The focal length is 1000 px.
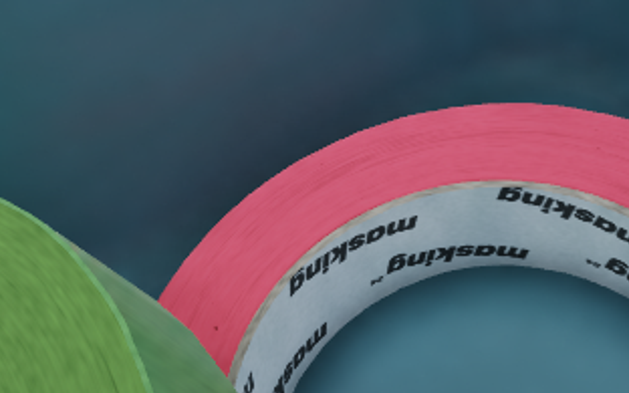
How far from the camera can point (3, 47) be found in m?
0.173

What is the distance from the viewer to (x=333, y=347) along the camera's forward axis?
0.626 ft

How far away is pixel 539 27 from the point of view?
0.214 m

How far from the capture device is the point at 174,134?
0.649 ft

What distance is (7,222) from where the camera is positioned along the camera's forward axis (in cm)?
11.8

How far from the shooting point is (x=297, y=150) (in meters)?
0.213

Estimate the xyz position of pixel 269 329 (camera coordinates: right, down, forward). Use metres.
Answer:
(-0.008, 0.022, 0.171)

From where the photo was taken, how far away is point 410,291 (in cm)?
19.4

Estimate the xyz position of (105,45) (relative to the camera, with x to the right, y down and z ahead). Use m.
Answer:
(-0.038, -0.028, 0.181)

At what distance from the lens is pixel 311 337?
0.185 metres

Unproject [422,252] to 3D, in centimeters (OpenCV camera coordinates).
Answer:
(2.0, 1.0, 18.8)

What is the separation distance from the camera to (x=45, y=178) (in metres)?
0.192
